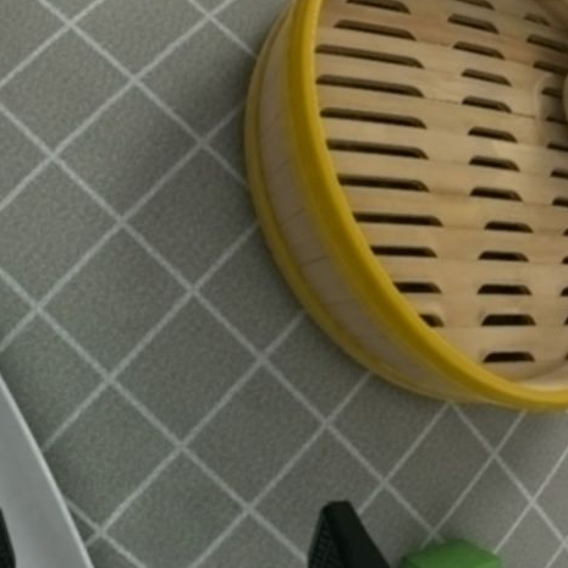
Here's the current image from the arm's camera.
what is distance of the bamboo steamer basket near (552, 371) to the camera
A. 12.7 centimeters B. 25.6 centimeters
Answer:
B. 25.6 centimeters
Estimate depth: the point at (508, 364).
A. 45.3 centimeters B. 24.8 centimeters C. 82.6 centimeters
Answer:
B. 24.8 centimeters
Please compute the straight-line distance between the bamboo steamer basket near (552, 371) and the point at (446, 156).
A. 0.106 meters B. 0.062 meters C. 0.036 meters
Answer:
A. 0.106 meters
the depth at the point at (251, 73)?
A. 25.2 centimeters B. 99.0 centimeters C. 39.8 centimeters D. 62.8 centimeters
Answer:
A. 25.2 centimeters
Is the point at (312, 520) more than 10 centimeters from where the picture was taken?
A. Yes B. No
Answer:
A. Yes
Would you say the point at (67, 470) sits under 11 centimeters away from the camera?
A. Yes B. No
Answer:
B. No
